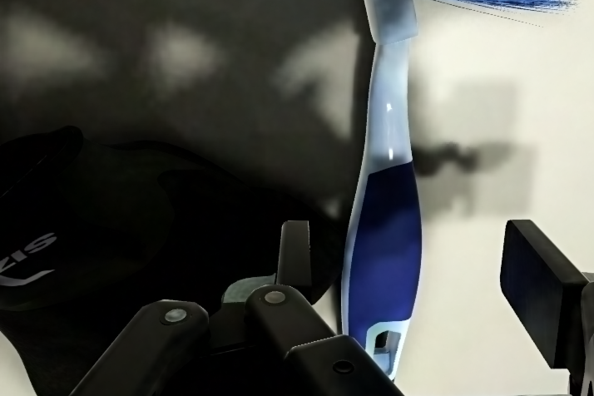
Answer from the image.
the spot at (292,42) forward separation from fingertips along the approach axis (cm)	6.5
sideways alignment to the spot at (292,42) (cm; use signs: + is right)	-3.0
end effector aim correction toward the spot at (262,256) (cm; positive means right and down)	-4.2, 3.0
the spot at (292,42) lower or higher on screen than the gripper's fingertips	higher
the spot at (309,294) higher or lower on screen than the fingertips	lower
